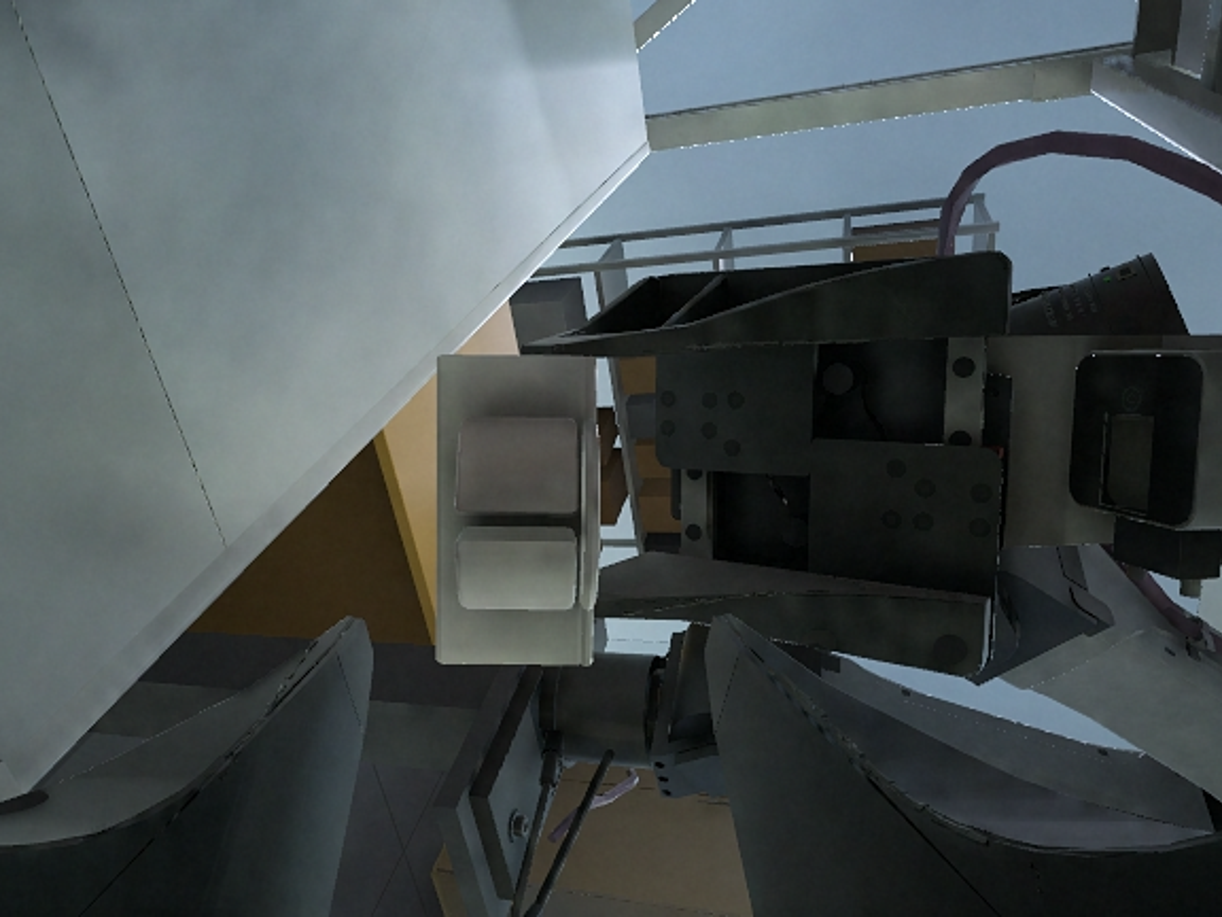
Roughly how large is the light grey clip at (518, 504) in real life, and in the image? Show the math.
Actual span ≈ 6.0 cm
Edges: (518, 355), (518, 664)
Apparent span = 664 − 355 = 309 px
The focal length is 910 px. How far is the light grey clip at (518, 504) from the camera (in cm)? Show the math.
Depth = focal length × actual span / apparent span = 910 × 6.0 / 309 = 17.7 cm
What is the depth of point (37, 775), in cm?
21.9
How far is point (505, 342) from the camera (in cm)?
197.1
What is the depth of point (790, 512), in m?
0.286
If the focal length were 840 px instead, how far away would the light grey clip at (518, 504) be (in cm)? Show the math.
Depth = focal length × actual span / apparent span = 840 × 6.0 / 309 = 16.3 cm
